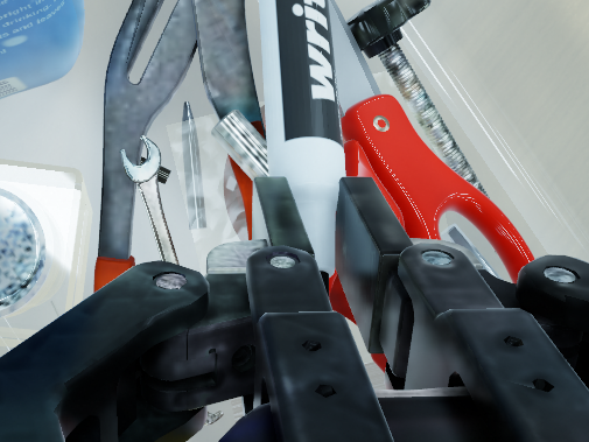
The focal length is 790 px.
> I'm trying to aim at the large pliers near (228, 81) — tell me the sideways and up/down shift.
left by 1.4 cm and up by 1.2 cm
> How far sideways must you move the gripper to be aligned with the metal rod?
right by 2.8 cm
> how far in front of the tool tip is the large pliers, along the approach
approx. 7.2 cm
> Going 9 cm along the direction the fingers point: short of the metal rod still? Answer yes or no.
no
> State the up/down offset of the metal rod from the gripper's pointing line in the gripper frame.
up by 3.0 cm
